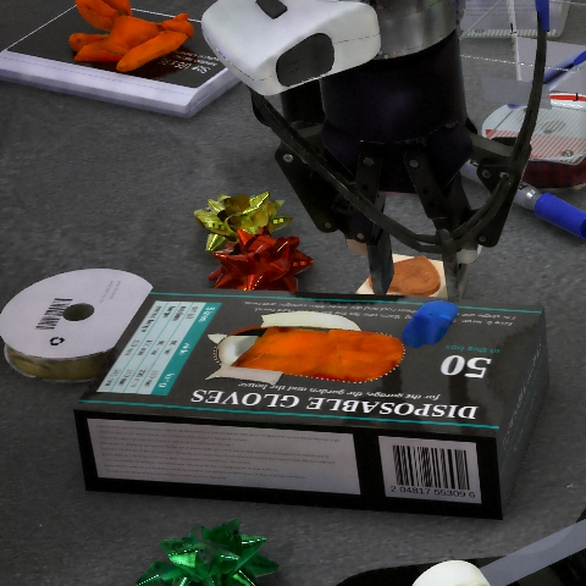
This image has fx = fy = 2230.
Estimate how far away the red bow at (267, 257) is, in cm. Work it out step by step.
Actual size: about 6.4 cm
Edges: (213, 256), (313, 259)
Size in pixels = sqrt((313 - 213)^2 + (259 - 256)^2) = 100 px
Distance from the camera = focal length * actual size / size in pixels = 2230 * 6.4 / 100 = 142.7 cm
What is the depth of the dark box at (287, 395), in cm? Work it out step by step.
Actual size: about 25.1 cm
Edges: (91, 381), (539, 413)
Size in pixels = sqrt((539 - 91)^2 + (413 - 381)^2) = 449 px
Distance from the camera = focal length * actual size / size in pixels = 2230 * 25.1 / 449 = 124.7 cm
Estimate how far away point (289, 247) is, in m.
1.439
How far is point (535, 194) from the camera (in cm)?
148.4
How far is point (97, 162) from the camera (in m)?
1.606
